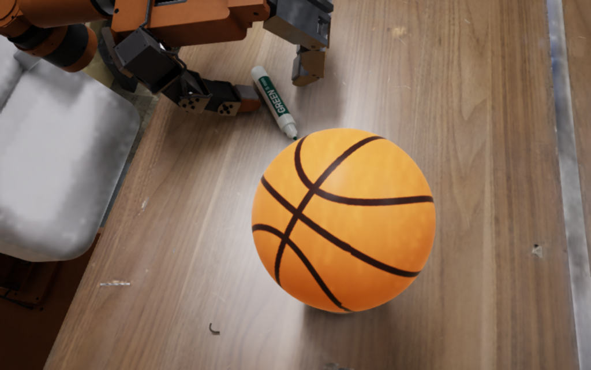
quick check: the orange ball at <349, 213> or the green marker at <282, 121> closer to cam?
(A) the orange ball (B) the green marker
(A)
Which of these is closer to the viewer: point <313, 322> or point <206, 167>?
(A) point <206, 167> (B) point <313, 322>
(B)
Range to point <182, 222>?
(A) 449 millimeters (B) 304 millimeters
(A)
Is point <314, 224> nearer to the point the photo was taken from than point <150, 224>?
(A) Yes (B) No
(A)
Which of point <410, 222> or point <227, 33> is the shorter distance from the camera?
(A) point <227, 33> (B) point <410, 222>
(B)
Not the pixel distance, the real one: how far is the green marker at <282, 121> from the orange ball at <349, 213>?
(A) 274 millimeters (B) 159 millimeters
(A)
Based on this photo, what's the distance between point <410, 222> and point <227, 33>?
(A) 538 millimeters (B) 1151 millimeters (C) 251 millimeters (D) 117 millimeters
(C)
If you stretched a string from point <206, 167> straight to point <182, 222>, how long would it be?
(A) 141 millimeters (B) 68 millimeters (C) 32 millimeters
(B)
